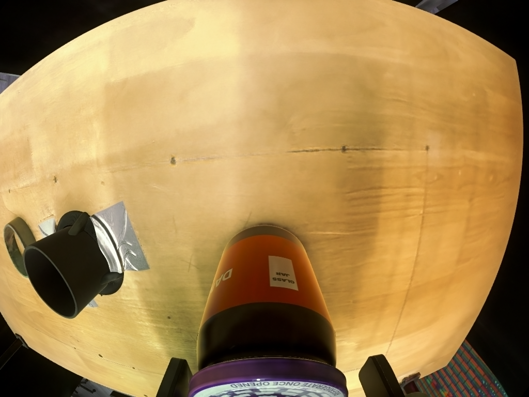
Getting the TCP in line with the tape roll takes 33.6 centimeters left and 2.6 centimeters up.
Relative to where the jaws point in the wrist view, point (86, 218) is 3.9 centimeters up.
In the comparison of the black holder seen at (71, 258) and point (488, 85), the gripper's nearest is the black holder.
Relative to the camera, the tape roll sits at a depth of 16.5 centimeters.
